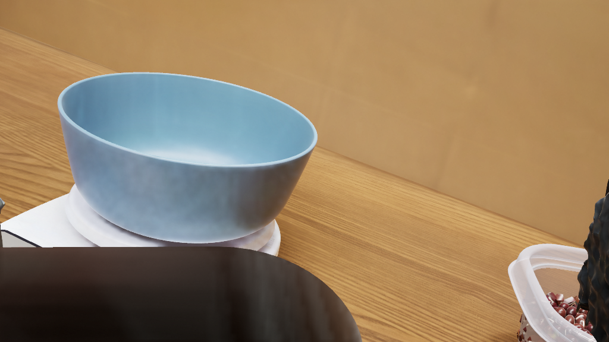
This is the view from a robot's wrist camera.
I'm wondering how far the blue bowl at (x=238, y=167) is from the spot at (x=549, y=135). (Unit: centimetres) Just the number. Answer: 36.2
Estimate how far from the lens the blue bowl at (x=238, y=167) is. (Unit: centimetres) Just the number. Answer: 35.6
Of the spot at (x=452, y=88) and the spot at (x=307, y=236), which is a longer way from the camera? Answer: spot at (x=452, y=88)
I want to know how far the spot at (x=78, y=265) is from the camera. (Unit: centimetres) Just the number. Answer: 2.3
Depth reading at the spot at (x=549, y=135), in centimetres? Just the number. Answer: 59.9
Which lies at the greater depth: the spot at (x=367, y=221) or the spot at (x=358, y=66)? Answer: spot at (x=358, y=66)
